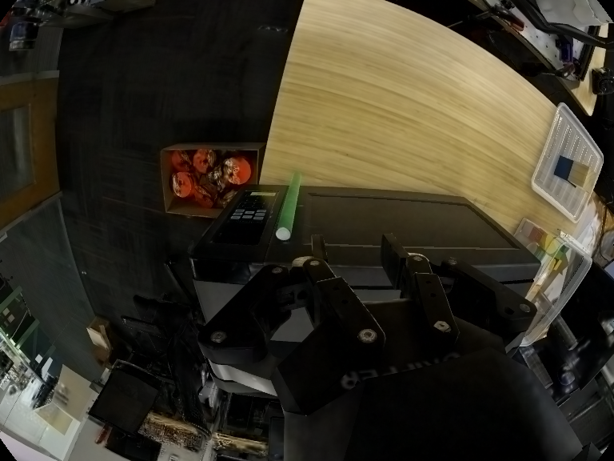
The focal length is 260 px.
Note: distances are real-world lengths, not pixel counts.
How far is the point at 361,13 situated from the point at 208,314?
1.656 feet

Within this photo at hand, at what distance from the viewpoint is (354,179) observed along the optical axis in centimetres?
45.2

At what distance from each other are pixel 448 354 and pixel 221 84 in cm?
141.1

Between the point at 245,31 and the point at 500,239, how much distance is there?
4.480 ft

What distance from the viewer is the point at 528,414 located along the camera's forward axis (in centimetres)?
2.1

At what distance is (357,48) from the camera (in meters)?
0.342

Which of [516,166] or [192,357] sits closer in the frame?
[516,166]

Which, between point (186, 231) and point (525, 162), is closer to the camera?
point (525, 162)

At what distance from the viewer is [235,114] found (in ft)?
3.948

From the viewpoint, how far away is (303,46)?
1.130ft

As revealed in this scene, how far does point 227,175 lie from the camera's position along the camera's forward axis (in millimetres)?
1176

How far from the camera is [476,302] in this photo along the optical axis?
10.0cm

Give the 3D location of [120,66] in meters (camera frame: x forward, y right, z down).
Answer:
(1.017, -1.120, -0.981)

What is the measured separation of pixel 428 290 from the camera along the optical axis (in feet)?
0.297

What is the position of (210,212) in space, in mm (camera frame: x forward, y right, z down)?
(1292, -513, -96)

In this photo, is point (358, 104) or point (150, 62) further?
point (150, 62)

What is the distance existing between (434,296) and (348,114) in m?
0.382
